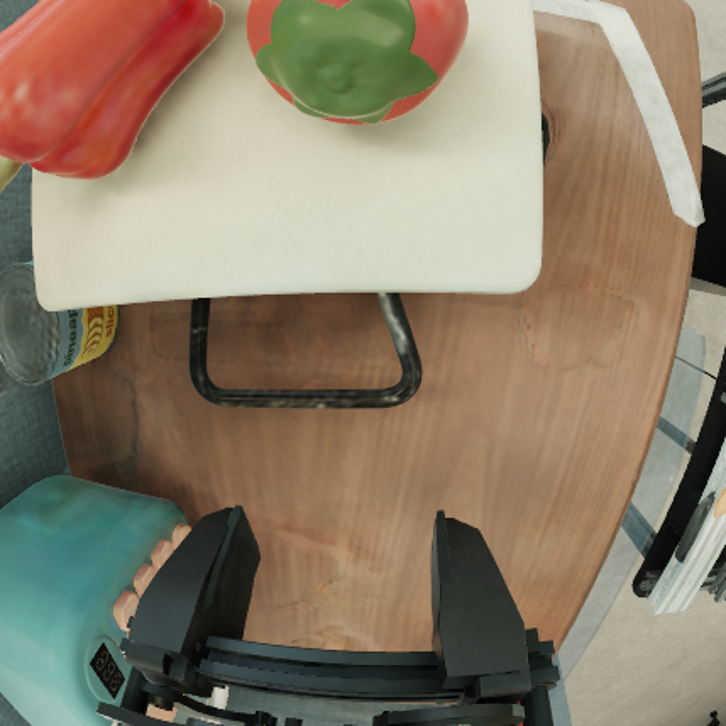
- the red strawberry seen at (342, 46) to the surface at (344, 611) straight line: 12 inches
- far object the surface at (275, 154) vs the red bell pepper seen at (75, 109): the surface at (275, 154)
- the red strawberry seen at (342, 46) range from camera: 2 inches
